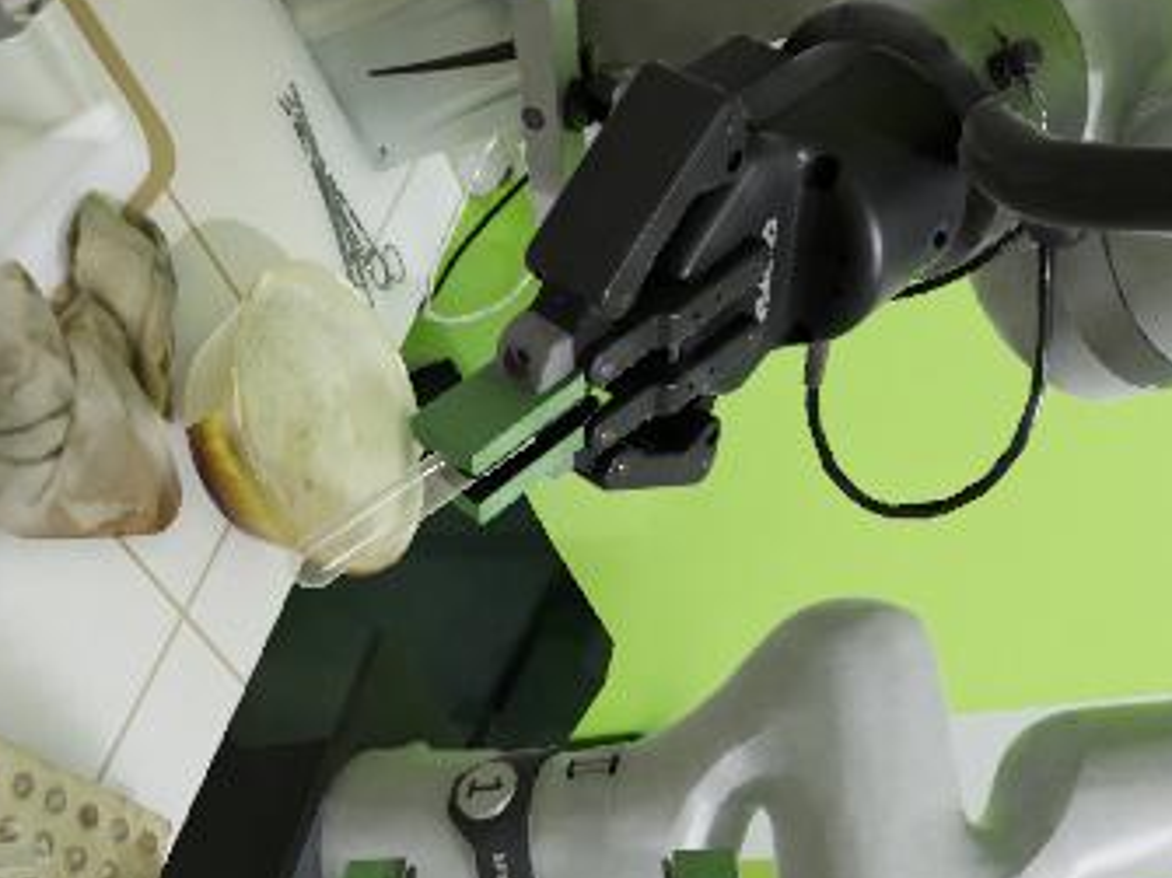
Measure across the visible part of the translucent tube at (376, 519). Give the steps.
True size ≈ 4.9 cm
Endpoints: (291, 576), (457, 466)
Size in pixels = sqrt((457 - 291)^2 + (576 - 466)^2) = 199 px
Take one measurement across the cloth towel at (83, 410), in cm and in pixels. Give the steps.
True size ≈ 15.0 cm
Endpoints: (14, 259), (140, 534)
Size in pixels = sqrt((140 - 14)^2 + (534 - 259)^2) = 302 px
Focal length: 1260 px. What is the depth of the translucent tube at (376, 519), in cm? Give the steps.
Distance = focal length * true size / size in pixels = 1260 * 4.9 / 199 = 31.0 cm
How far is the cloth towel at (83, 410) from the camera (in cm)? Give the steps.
Distance = focal length * true size / size in pixels = 1260 * 15.0 / 302 = 62.6 cm
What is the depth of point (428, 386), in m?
1.116
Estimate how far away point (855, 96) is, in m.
0.344
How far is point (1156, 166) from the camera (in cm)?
26.7
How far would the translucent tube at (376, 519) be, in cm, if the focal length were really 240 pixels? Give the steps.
Distance = focal length * true size / size in pixels = 240 * 4.9 / 199 = 5.9 cm
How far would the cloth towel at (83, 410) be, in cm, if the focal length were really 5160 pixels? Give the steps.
Distance = focal length * true size / size in pixels = 5160 * 15.0 / 302 = 256.3 cm
